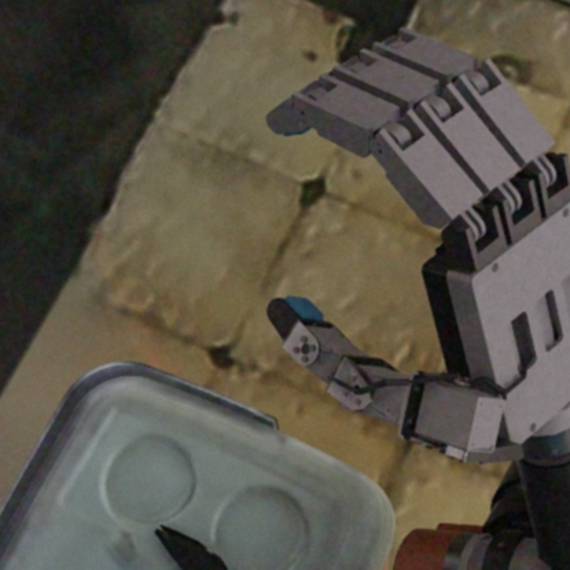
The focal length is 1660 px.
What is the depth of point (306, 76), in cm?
260.9
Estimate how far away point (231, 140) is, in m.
2.57
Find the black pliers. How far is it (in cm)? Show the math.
Location: (177, 550)
Opposite edges: (179, 566), (197, 541)
Span in the image = √((197 − 179)² + (566 − 541)²) = 31 px
Actual span ≈ 2.3 cm
Distance from the camera = focal length × actual span ÷ span in the image = 1660 × 2.3 ÷ 31 = 123.2 cm
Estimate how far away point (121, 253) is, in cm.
250.7
